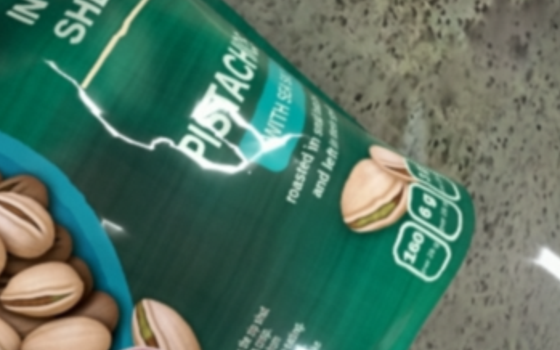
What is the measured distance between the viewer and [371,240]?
0.338 feet

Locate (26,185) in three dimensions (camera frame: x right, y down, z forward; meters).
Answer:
(-0.051, 0.002, 0.073)

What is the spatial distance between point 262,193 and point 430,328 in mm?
141

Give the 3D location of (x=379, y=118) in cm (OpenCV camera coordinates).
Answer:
(3.2, -2.1, 17.9)

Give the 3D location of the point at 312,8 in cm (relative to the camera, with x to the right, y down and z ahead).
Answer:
(0.7, -5.8, 15.7)

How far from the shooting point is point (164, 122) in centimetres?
8.6

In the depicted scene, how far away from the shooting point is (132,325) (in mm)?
79

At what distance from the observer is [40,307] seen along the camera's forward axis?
72 mm

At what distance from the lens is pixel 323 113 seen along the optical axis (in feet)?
0.367

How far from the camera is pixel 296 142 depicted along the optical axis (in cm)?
9.8

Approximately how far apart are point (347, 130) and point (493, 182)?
5.05 inches

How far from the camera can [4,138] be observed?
72 mm

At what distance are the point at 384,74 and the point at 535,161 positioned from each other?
9.7 cm

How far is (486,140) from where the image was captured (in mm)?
216

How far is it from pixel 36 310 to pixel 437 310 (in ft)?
0.570

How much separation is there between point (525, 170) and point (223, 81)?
0.180 m

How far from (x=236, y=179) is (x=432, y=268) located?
0.167 ft

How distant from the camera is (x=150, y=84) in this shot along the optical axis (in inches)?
3.52
